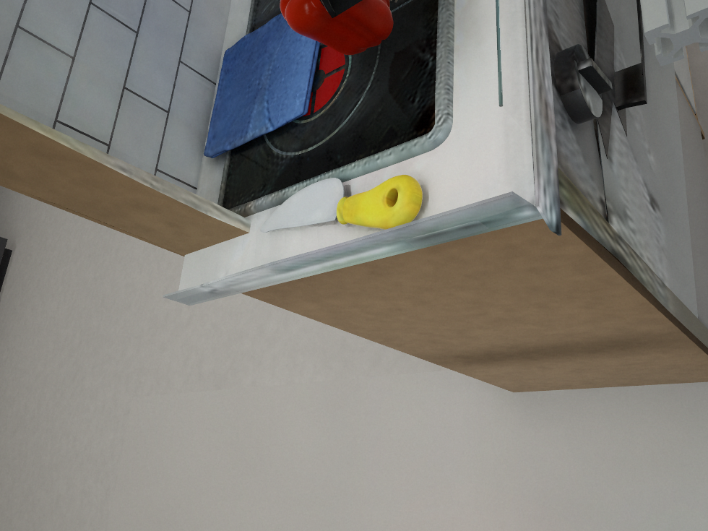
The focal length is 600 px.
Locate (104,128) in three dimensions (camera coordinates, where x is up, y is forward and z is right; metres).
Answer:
(0.094, 0.412, -0.172)

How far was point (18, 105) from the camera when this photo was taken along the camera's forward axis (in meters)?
0.370

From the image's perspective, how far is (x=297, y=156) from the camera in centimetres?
38.3

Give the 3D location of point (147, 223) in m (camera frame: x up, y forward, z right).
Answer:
(0.028, 0.395, -0.137)

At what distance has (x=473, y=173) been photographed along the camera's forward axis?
290 millimetres

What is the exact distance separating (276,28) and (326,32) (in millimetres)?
146

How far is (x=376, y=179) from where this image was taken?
0.334 metres

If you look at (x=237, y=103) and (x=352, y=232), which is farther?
(x=237, y=103)

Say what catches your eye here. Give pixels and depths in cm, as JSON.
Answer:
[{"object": "blue cloth", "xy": [258, 76], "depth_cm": 43.8}]

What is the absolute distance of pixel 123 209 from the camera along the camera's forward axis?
377 mm

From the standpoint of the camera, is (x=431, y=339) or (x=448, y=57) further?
(x=431, y=339)

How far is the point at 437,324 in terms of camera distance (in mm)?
522

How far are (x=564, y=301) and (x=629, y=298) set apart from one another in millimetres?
44

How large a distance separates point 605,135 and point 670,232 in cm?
14.5

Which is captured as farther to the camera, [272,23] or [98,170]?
[272,23]

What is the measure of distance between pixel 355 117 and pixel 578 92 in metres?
0.125

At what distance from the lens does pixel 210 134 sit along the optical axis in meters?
0.459

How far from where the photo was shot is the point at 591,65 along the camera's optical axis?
12.55 inches
